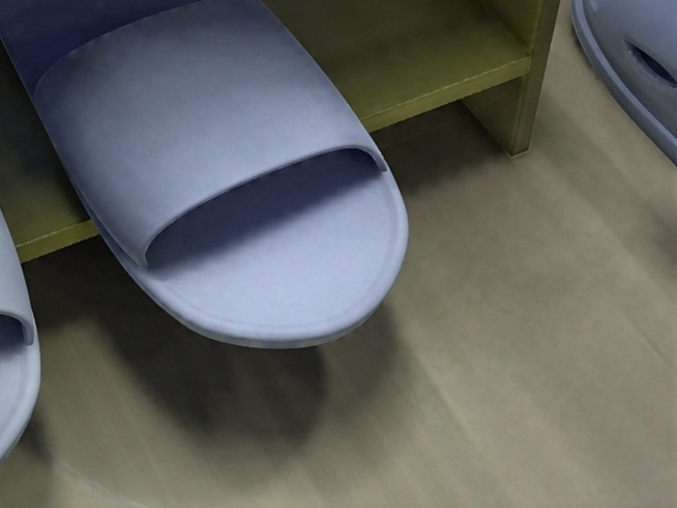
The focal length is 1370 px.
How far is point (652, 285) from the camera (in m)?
0.53
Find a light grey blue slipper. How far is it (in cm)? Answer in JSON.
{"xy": [110, 54], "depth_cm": 45.5}
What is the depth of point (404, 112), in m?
0.52
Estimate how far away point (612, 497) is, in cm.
47.2
